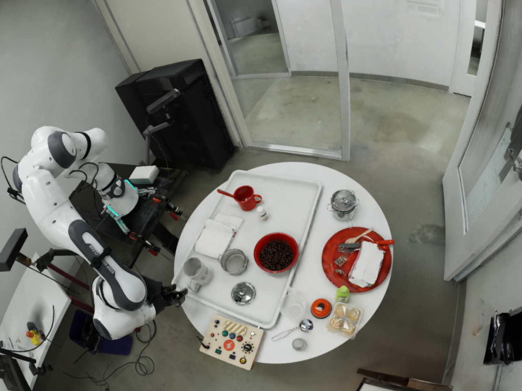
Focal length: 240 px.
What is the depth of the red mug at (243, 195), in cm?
103.4
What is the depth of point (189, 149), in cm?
233.5
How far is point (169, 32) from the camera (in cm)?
164.7
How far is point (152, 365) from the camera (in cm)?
133.7
